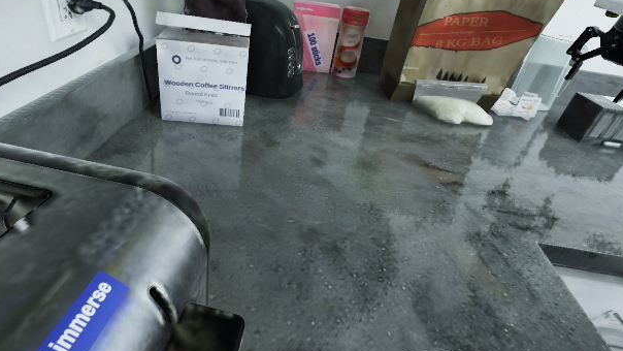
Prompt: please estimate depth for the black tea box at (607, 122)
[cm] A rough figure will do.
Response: 78 centimeters from the camera.

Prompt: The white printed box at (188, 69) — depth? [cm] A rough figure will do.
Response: Roughly 54 centimeters.

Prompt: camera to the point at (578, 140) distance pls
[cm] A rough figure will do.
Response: That's 81 centimeters.

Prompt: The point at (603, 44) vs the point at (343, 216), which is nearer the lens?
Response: The point at (343, 216) is closest.

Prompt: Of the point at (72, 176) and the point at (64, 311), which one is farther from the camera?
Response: Probably the point at (72, 176).

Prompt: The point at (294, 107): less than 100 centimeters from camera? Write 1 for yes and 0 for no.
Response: 1

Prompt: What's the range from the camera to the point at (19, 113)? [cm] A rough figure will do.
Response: Estimated at 35 centimeters.

